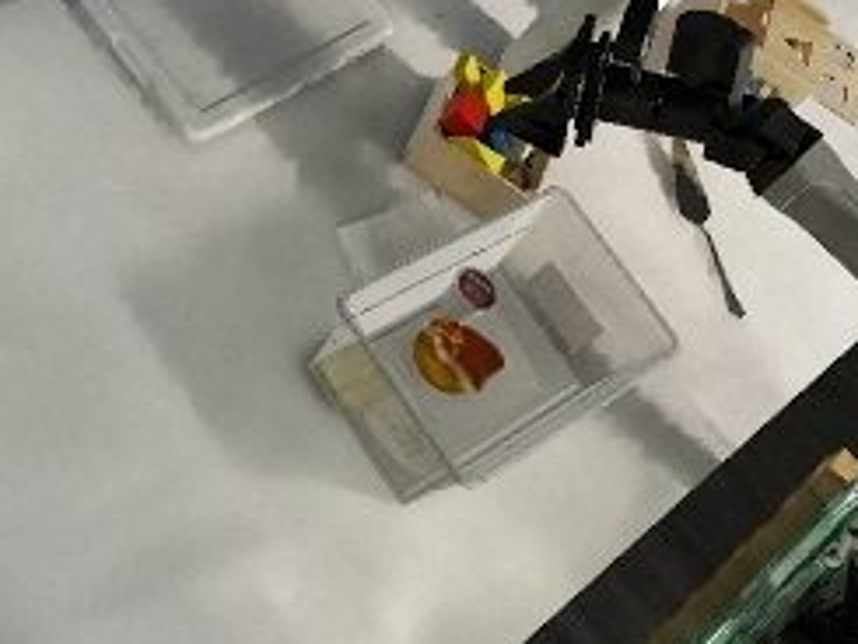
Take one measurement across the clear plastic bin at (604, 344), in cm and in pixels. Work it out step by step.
Real size: about 20.4 cm
Opposite edges: (424, 249), (551, 440)
Apparent size = sqrt((551 - 424)^2 + (440 - 249)^2) = 229 px
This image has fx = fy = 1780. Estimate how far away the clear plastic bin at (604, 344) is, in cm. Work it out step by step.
Depth = focal length * real size / apparent size = 1780 * 20.4 / 229 = 158.6 cm
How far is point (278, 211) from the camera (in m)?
1.723
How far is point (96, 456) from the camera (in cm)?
149.1
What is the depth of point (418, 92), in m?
1.898
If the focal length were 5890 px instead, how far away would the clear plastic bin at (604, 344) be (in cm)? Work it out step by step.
Depth = focal length * real size / apparent size = 5890 * 20.4 / 229 = 524.7 cm
